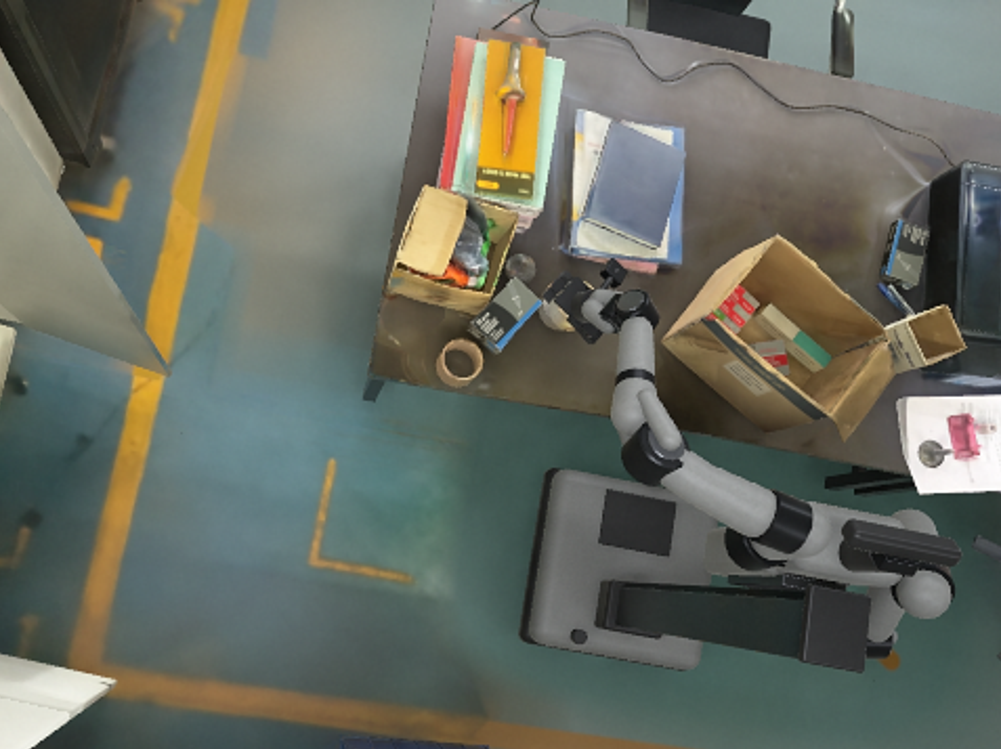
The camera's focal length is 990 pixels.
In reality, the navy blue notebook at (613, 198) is 0.2 m wide.
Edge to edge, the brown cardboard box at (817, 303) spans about 0.4 m.
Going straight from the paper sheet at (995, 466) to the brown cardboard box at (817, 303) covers 0.6 m.
